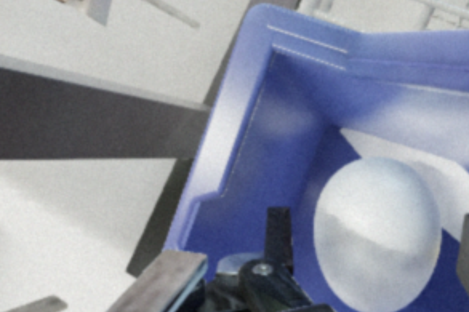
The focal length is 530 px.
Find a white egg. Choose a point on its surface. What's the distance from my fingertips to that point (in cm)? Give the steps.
Where the fingertips would meet: pixel (371, 235), depth ≈ 16.9 cm
White egg: pixel (373, 239), depth ≈ 16.4 cm
Ahead = object depth − fingertip depth = 16.4 − 16.9 = -0.5 cm
Right of the fingertips ≈ 0.0 cm
Down from the fingertips ≈ 0.1 cm
Total distance = √(ahead² + right² + down²) = √((-0.5)² + 0.0² + 0.1²) = 0.5 cm
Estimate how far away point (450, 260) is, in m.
0.208
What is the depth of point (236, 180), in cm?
17.1
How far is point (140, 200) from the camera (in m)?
1.041
